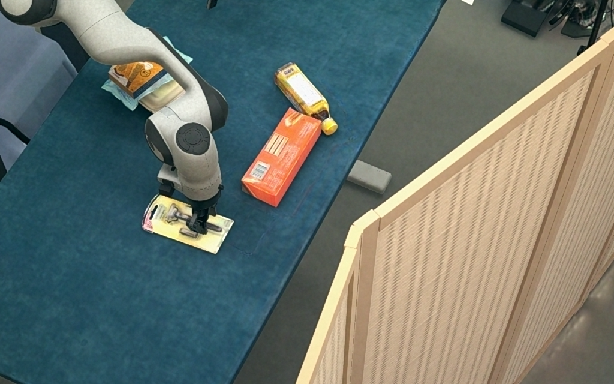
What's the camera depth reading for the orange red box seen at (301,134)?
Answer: The orange red box seen at (301,134) lies at roughly 2.68 m from the camera.
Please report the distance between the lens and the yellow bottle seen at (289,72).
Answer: The camera sees the yellow bottle seen at (289,72) at a depth of 2.76 m.
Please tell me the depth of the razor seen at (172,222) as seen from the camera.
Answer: The z-distance from the camera to the razor seen at (172,222) is 2.61 m.
